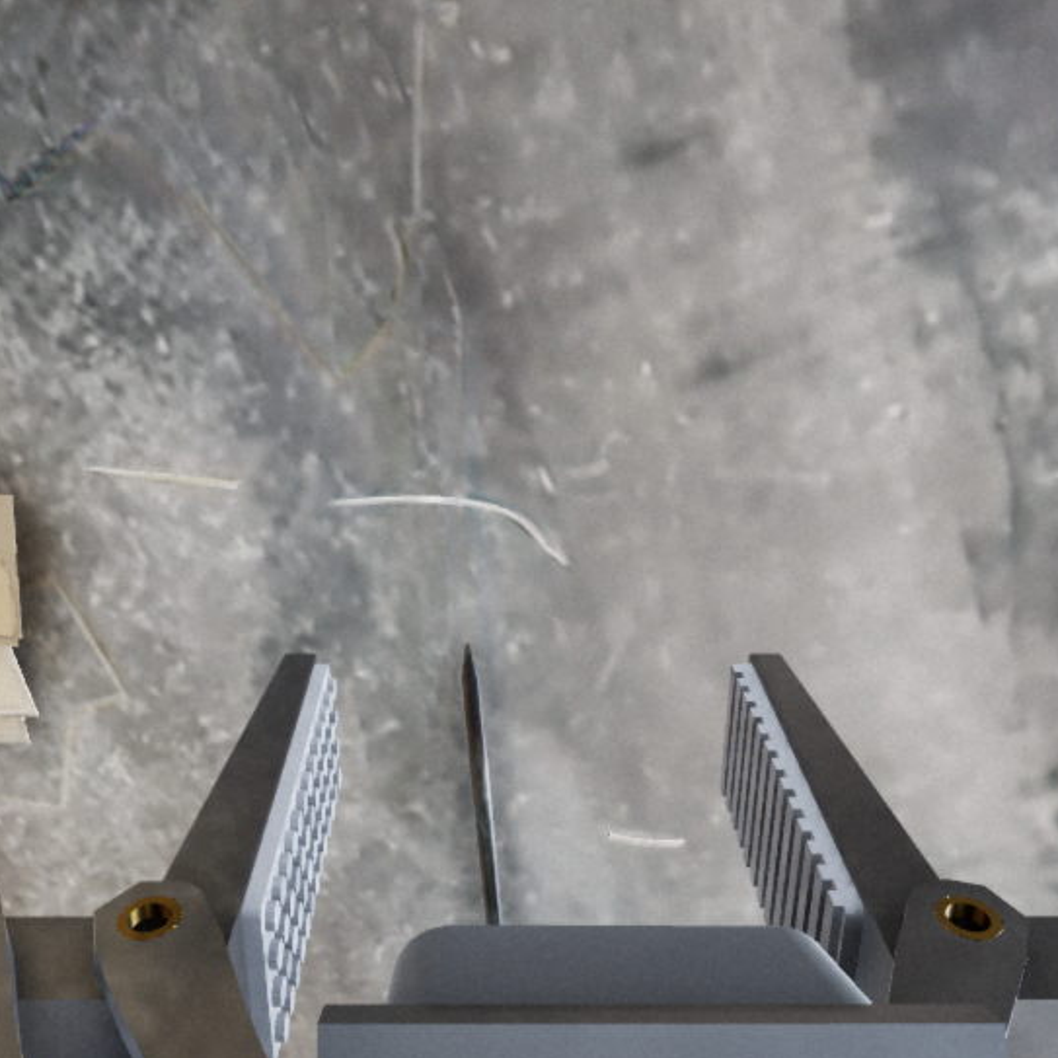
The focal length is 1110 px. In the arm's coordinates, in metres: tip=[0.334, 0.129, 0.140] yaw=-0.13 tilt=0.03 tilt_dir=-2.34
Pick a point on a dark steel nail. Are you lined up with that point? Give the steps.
Dark steel nail: at (484, 811)
Spot straight below the gripper: (525, 546)
Error right in the image ≈ -0.008 m
Error up in the image ≈ -0.064 m
Image right, in the arm's axes = (cos(yaw), sin(yaw)) = (cos(-0.13), sin(-0.13)) = (0.992, -0.130)
Image up, in the arm's axes = (-sin(yaw), cos(yaw)) = (0.130, 0.992)
Move = error right · image right + error up · image up = -0.008 · (0.992, -0.130) + (-0.064) · (0.130, 0.992) = (-0.016, -0.062) m
New position = tip + move = (0.334, 0.129) + (-0.016, -0.062) = (0.318, 0.067) m
Distance to move = √((-0.016)² + (-0.062)²) = 0.064 m
Lined up (within 0.02 m)? 0.064 ≥ 0.02, so no
